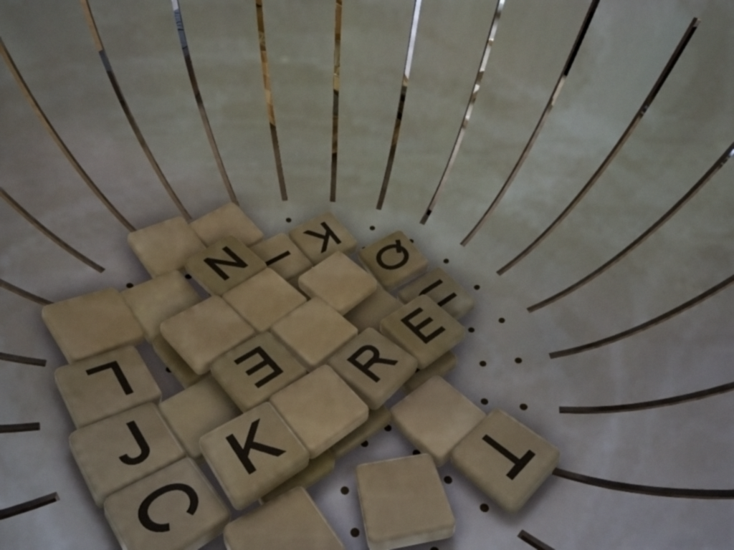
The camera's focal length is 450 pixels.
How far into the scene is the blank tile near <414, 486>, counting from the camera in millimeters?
101
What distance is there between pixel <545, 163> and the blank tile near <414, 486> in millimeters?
113
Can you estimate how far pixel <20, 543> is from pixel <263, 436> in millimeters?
47
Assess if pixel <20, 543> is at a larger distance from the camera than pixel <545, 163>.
no
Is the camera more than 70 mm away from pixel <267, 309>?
yes
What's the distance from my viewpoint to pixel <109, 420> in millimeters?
104
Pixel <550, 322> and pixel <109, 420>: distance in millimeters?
122
